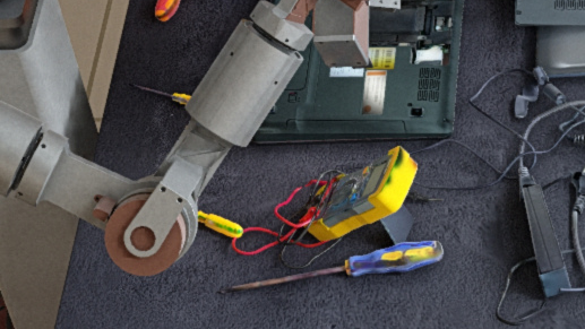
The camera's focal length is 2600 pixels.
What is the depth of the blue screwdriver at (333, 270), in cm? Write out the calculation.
True size ≈ 24.7 cm
Endpoints: (220, 293), (442, 249)
Size in the image = sqrt((442 - 220)^2 + (293 - 249)^2) = 226 px
Depth = focal length * true size / size in the image = 2600 * 24.7 / 226 = 284.2 cm
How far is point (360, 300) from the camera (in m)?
2.797
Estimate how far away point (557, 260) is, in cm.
274.5
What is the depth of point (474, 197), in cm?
288.2
